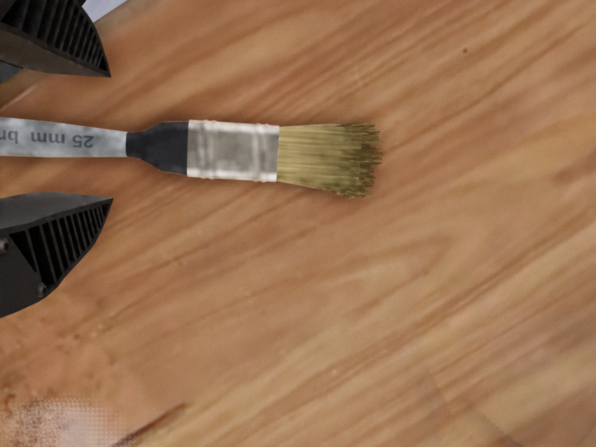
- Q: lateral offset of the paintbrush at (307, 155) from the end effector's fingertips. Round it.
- right by 8 cm
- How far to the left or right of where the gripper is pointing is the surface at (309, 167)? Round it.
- right by 8 cm
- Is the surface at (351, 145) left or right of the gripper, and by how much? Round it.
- right by 10 cm
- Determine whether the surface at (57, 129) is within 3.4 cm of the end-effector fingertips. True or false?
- true
